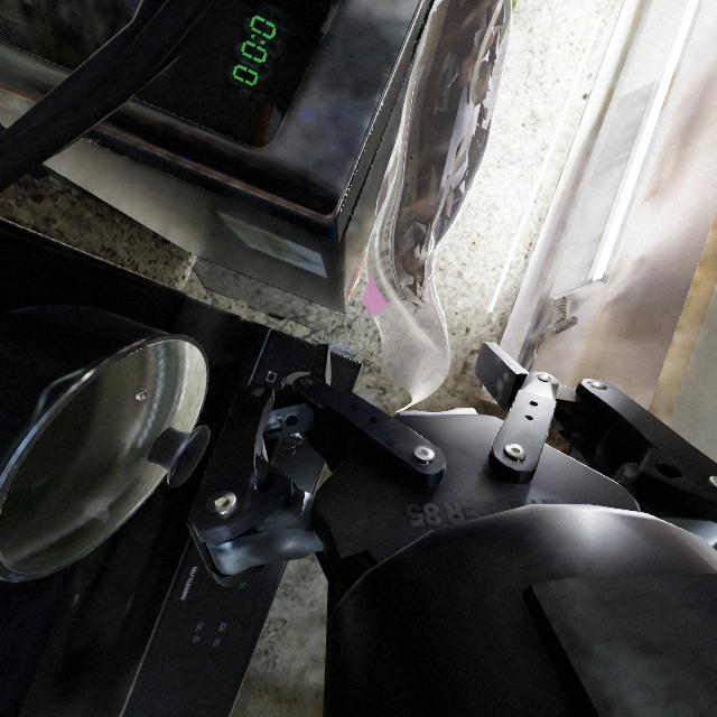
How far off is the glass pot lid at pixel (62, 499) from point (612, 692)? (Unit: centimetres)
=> 27.2 centimetres.
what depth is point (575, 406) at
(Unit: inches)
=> 4.4 inches.
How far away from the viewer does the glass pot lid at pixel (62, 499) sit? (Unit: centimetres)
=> 17.9 centimetres.
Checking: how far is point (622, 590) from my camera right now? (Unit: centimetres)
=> 2.9 centimetres.
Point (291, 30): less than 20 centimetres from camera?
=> Yes.
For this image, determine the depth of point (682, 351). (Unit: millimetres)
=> 234 millimetres.
